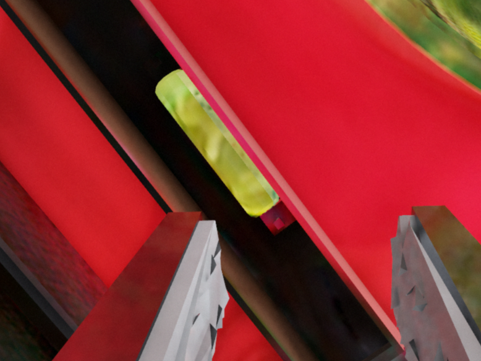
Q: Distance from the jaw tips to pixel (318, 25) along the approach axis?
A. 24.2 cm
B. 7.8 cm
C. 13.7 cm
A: B
